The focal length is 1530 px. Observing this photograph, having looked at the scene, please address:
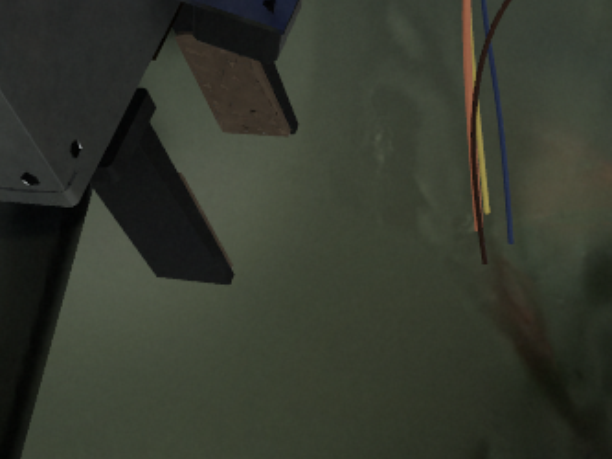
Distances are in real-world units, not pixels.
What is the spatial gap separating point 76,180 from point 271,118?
0.419 feet

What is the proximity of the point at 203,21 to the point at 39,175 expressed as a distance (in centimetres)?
6.6

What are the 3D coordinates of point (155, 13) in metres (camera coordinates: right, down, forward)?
(-0.039, -0.055, 0.393)

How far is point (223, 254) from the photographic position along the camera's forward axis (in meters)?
0.455

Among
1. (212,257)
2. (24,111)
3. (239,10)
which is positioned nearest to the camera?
(24,111)

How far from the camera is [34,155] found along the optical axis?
354mm

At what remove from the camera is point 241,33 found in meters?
0.396

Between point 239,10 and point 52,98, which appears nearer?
point 52,98

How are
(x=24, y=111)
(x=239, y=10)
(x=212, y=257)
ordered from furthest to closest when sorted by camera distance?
1. (x=212, y=257)
2. (x=239, y=10)
3. (x=24, y=111)

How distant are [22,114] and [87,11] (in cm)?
3.5

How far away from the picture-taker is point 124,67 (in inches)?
15.03

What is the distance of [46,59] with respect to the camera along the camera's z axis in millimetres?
352

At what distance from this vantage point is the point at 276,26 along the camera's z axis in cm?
38.6

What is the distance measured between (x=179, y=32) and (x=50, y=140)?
121mm

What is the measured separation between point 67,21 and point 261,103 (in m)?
0.130

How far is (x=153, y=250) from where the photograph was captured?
1.501ft

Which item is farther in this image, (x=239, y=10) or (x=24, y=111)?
(x=239, y=10)

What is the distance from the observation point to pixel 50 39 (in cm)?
35.3

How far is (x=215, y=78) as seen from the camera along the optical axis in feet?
1.568

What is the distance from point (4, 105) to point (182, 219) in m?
0.102

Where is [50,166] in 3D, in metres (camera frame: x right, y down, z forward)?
(-0.060, -0.015, 0.357)

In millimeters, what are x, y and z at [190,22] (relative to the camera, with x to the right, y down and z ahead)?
(-35, -62, 464)

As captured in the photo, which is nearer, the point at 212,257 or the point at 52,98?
the point at 52,98
